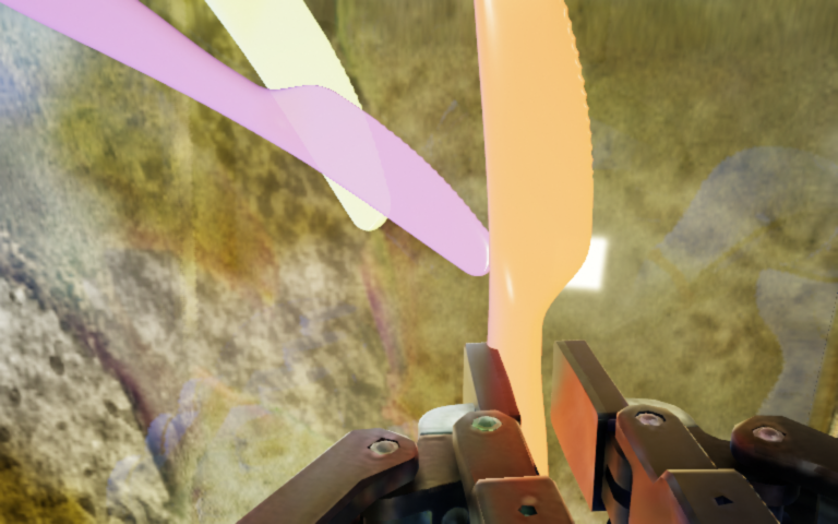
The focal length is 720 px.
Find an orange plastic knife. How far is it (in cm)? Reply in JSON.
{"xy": [554, 248], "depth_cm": 15.2}
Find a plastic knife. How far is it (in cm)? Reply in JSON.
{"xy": [405, 175], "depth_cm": 20.3}
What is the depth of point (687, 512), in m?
0.094
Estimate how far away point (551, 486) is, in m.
0.099
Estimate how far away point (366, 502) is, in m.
0.108
